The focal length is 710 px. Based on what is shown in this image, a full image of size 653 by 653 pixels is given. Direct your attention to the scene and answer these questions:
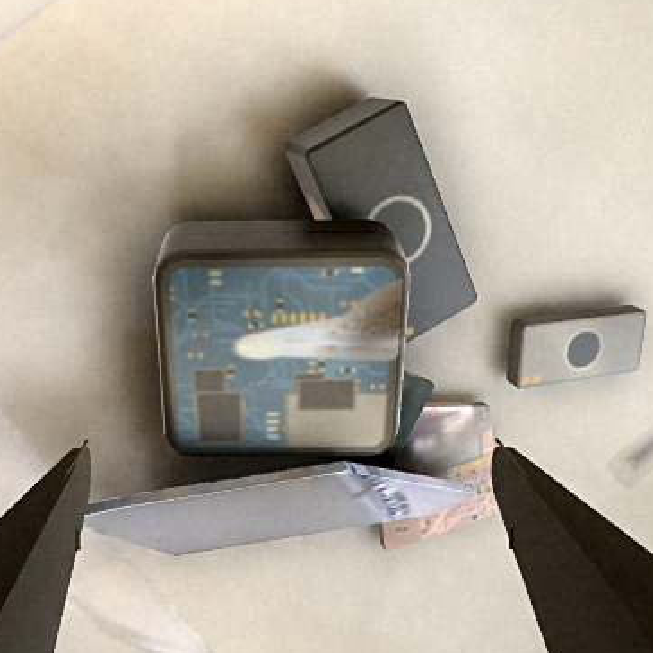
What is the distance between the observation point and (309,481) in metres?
0.122

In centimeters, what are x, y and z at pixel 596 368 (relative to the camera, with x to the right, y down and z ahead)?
(5.8, 0.8, 16.5)

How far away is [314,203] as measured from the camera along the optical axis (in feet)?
0.408

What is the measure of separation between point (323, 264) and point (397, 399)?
28 millimetres

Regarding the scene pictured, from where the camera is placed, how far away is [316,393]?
119 millimetres

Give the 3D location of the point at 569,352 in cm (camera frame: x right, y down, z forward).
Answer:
(5.1, 0.4, 16.0)

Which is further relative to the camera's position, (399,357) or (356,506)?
(356,506)

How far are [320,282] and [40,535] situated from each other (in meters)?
0.054

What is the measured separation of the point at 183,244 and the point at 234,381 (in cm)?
2.4

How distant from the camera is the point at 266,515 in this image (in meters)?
0.134

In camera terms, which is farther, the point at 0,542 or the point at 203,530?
the point at 203,530

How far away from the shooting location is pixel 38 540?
0.235ft

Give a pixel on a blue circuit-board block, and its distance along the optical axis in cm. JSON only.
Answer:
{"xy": [234, 323], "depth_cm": 11.1}

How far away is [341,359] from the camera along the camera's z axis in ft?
0.381

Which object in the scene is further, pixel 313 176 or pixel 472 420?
pixel 472 420

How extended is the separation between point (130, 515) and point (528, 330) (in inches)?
3.45

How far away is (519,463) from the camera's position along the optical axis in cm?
9.4

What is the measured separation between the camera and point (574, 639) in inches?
3.09
